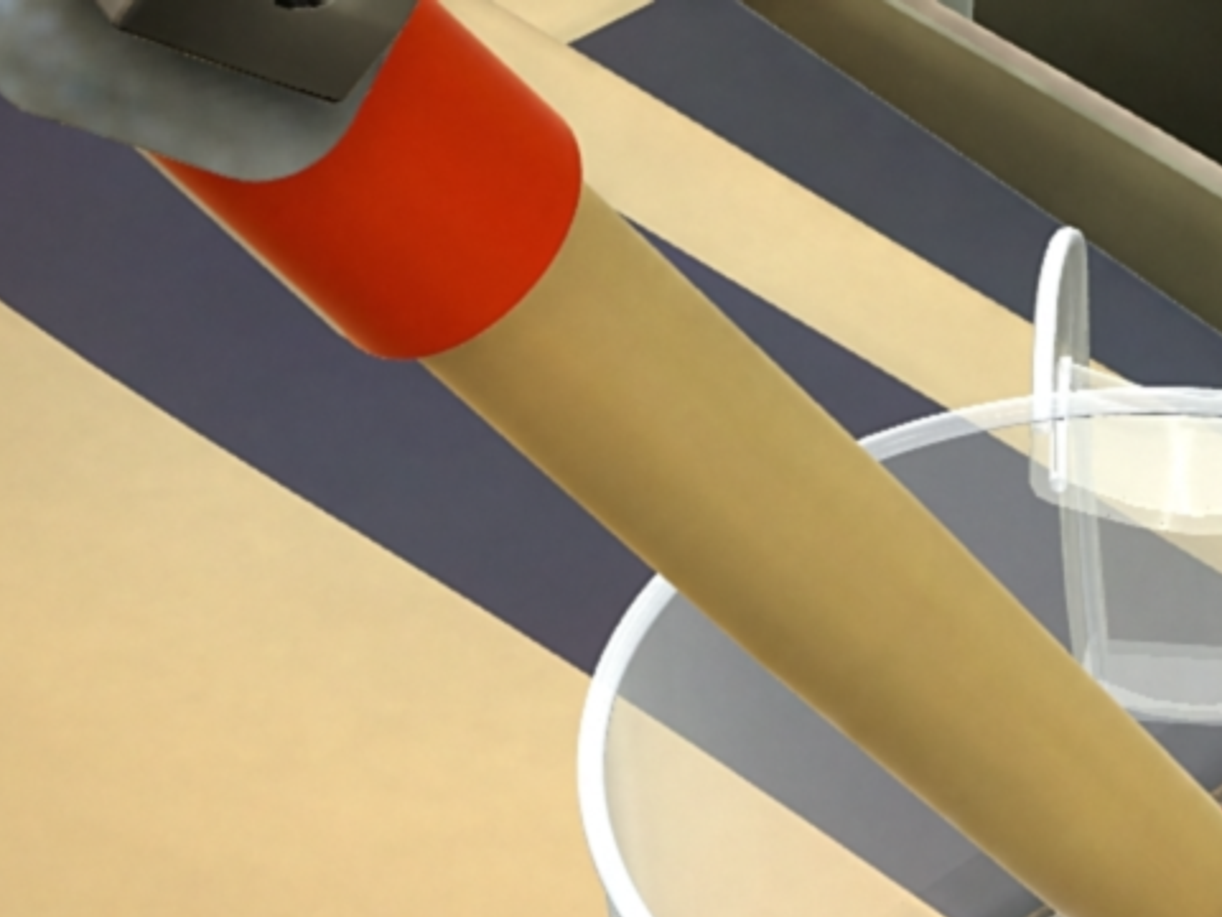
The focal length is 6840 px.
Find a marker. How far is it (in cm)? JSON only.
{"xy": [688, 449], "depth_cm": 37.6}
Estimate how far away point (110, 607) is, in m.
0.631
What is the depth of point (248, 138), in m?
0.343
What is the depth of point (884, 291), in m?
0.667
